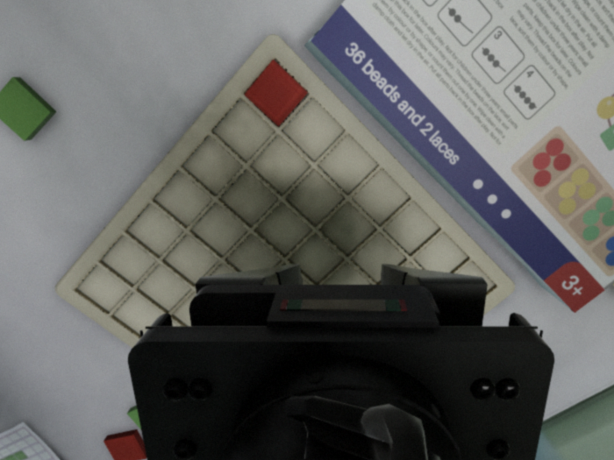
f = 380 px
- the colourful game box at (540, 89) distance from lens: 7.0 in
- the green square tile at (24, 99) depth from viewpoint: 9.0 in
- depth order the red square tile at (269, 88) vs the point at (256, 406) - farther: the red square tile at (269, 88)
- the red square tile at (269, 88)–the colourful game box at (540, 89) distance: 5.5 in
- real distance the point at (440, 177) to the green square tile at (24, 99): 9.3 in
